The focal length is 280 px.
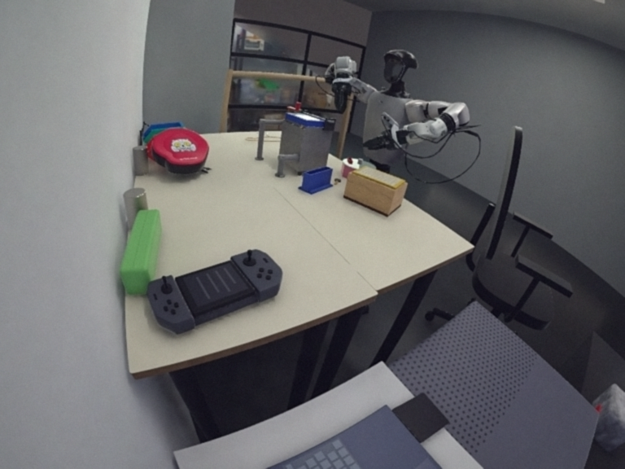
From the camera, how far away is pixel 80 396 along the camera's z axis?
0.416 ft

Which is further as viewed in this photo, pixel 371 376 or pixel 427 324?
pixel 427 324

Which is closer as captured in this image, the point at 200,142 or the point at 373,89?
the point at 200,142

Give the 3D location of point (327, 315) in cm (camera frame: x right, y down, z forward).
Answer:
(2.3, 12.4, 40.9)

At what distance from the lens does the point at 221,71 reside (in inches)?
55.98

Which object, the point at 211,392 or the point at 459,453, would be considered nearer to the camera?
the point at 459,453

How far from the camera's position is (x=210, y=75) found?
136.3 centimetres

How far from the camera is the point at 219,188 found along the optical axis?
2.383ft

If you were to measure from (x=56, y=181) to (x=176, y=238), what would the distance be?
350 mm

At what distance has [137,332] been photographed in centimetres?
31.0

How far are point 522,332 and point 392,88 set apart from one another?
170.1cm

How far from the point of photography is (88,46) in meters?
0.200

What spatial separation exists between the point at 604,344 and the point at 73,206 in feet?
6.893

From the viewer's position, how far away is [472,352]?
1.993 ft

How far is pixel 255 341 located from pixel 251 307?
0.061 metres

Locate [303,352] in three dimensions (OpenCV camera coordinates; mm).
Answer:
(-20, 272, 599)

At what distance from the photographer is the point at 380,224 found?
0.685 m
